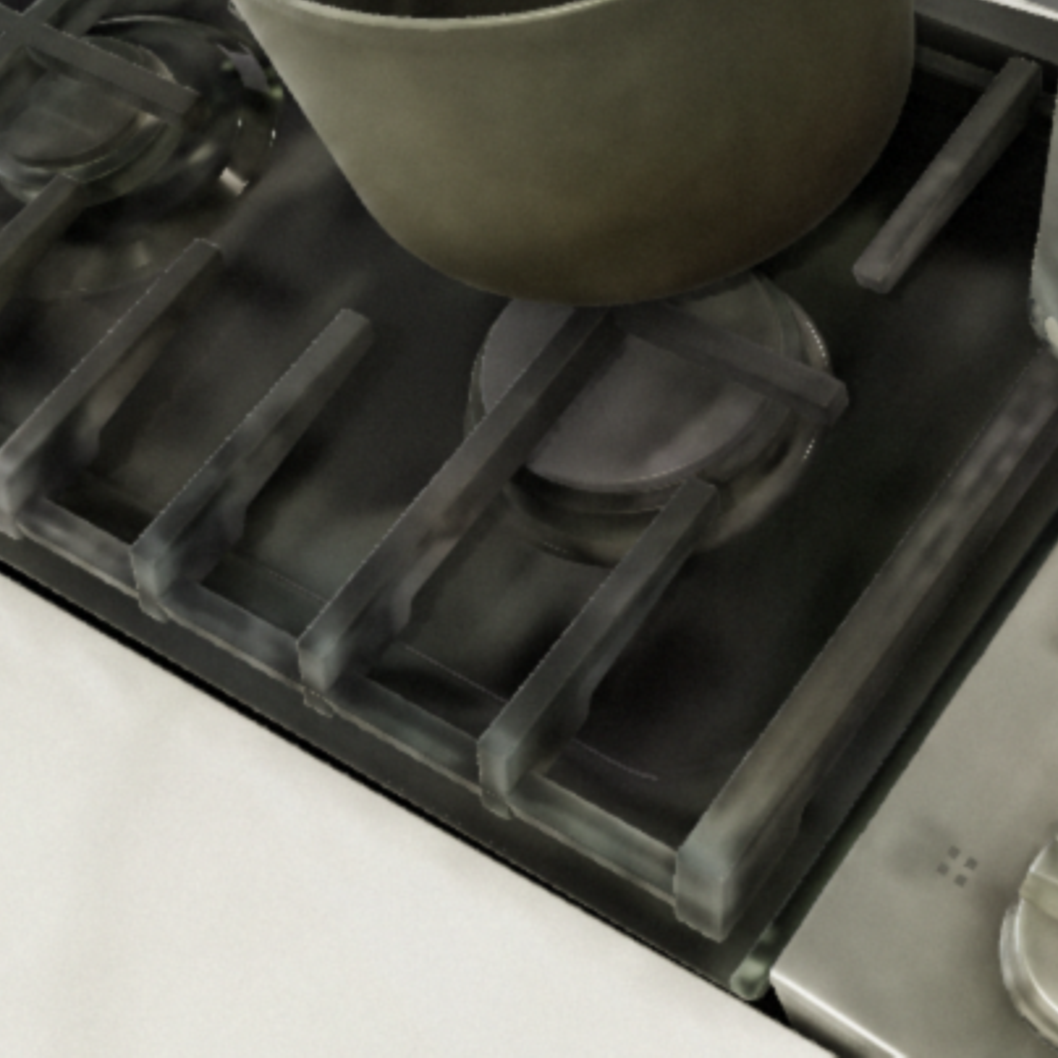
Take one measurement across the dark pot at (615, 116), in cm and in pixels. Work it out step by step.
Physical span ≈ 15.4 cm
Endpoints: (307, 116), (898, 116)
Span in the image = 898 − 307 = 591 px
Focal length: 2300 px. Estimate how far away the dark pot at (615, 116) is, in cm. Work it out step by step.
Depth = focal length × physical span ÷ span in the image = 2300 × 15.4 ÷ 591 = 59.9 cm
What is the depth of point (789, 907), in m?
0.552
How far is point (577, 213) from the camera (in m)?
0.575
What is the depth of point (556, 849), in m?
0.572
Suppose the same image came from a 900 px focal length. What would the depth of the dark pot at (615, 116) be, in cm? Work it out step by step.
Depth = focal length × physical span ÷ span in the image = 900 × 15.4 ÷ 591 = 23.5 cm
